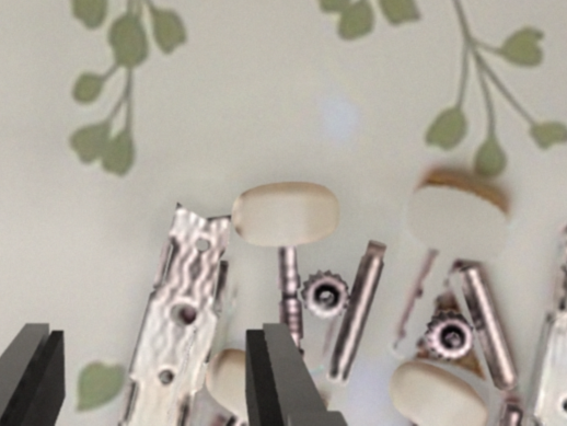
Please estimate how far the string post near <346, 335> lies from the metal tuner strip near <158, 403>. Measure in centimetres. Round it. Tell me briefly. They're about 5 centimetres apart.
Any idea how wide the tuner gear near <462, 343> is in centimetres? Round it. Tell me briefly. Maybe 1 centimetre.
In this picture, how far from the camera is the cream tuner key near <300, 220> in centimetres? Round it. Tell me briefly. About 20 centimetres from the camera.
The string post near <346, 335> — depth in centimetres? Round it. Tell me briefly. 20 centimetres.
